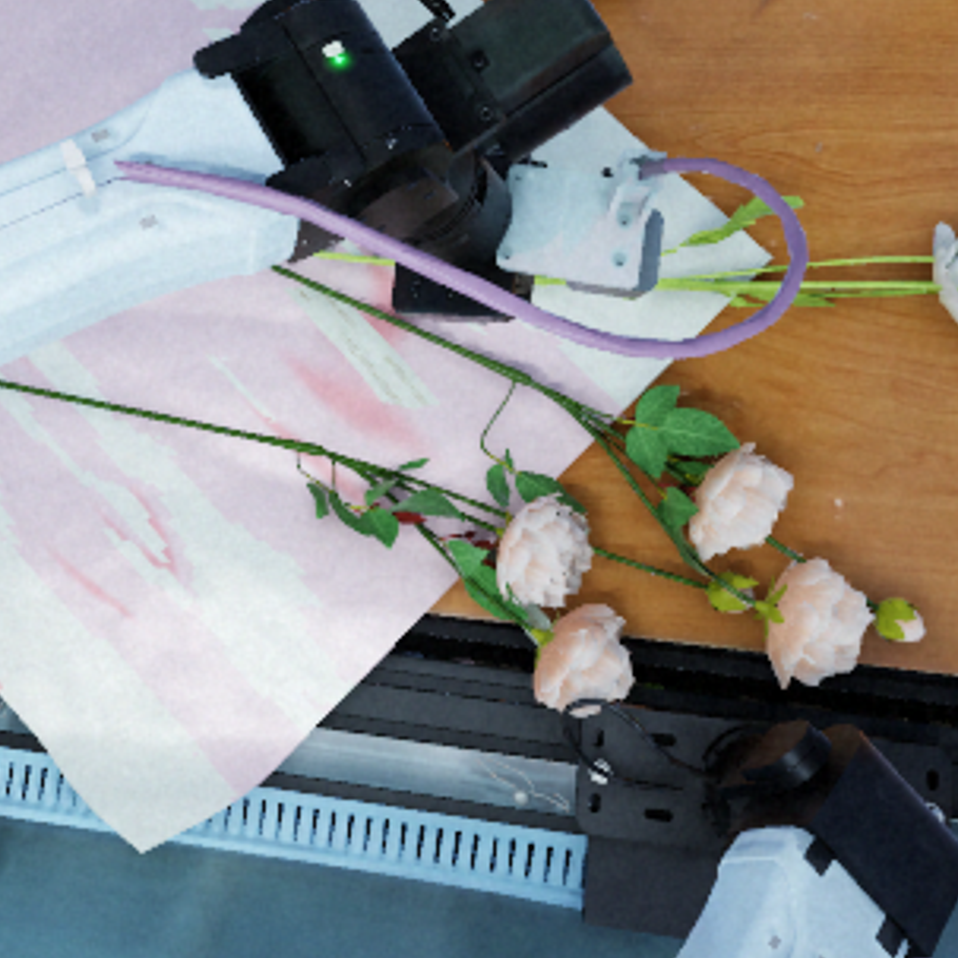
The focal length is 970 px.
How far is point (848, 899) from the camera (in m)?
0.396
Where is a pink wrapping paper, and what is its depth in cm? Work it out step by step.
Position in the image: (226, 614)
Edge pixels: (19, 392), (309, 732)
Size in pixels = √((309 − 19)² + (732 − 392)²) = 447 px
Physical size ≈ 29.2 cm
Depth = focal length × physical size ÷ size in pixels = 970 × 29.2 ÷ 447 = 63.4 cm
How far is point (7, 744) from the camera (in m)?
0.618
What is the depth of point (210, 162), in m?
0.306
